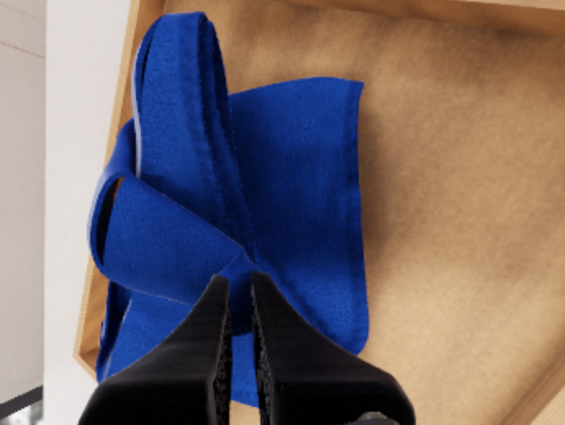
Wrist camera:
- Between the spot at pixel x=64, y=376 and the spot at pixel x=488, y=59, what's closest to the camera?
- the spot at pixel x=488, y=59
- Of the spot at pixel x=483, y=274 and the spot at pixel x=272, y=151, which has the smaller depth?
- the spot at pixel x=483, y=274
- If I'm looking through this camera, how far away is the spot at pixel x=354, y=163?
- about 0.135 m
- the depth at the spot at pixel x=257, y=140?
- about 0.157 m
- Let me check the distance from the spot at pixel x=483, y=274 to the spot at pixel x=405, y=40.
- about 0.099 m
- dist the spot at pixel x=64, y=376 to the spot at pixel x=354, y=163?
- about 0.360 m
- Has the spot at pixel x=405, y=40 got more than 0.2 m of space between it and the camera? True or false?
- false
